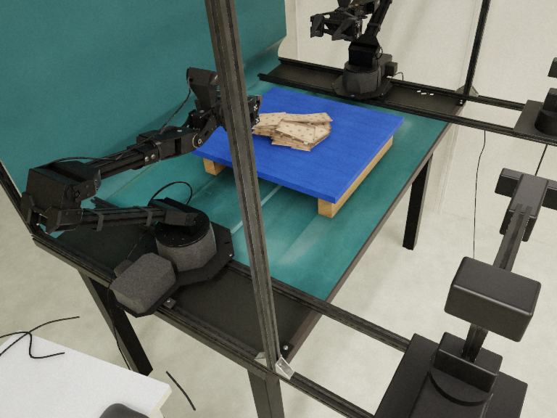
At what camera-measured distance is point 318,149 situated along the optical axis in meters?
1.230

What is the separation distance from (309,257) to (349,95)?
2.412ft

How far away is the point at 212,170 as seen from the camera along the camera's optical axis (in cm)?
132.4

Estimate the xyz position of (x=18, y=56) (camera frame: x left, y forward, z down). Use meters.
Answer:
(0.567, 0.978, -0.333)

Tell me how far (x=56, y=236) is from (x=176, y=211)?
46.4 centimetres

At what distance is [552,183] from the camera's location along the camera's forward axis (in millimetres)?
704

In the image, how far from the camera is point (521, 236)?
566 mm

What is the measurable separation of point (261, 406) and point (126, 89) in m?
0.909

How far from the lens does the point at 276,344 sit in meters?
0.780

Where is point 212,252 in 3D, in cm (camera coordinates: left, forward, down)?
(15.0, 101.4, 9.8)

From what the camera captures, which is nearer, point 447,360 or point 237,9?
point 447,360

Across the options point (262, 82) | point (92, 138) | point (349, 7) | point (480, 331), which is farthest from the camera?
point (262, 82)

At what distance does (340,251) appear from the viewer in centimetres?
106.3

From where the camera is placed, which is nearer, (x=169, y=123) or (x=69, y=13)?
(x=69, y=13)

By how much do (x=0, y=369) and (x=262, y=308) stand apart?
1.956ft

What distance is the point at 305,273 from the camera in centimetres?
102.0

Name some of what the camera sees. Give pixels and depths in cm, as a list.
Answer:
- spotted cloth (283, 131): 124.0 cm

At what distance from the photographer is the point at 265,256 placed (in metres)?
0.636
